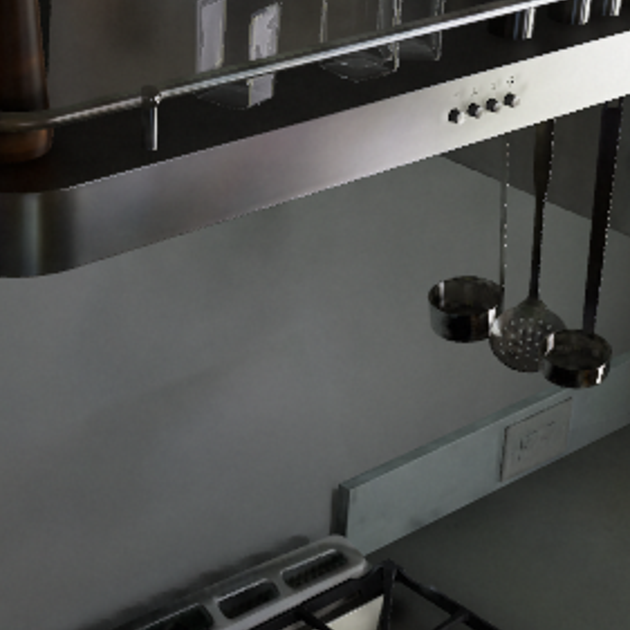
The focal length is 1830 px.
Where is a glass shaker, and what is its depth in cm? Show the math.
Position in the image: (254, 25)
Opposite edges: (195, 2), (281, 2)
Size in pixels = 281 − 195 = 86 px
Actual size ≈ 5.1 cm
Depth = focal length × actual size ÷ size in pixels = 1830 × 5.1 ÷ 86 = 108.5 cm
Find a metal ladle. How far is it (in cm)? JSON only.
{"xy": [563, 355], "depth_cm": 171.5}
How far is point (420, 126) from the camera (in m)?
1.158
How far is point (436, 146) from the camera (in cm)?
117.7
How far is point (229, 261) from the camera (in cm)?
178.2
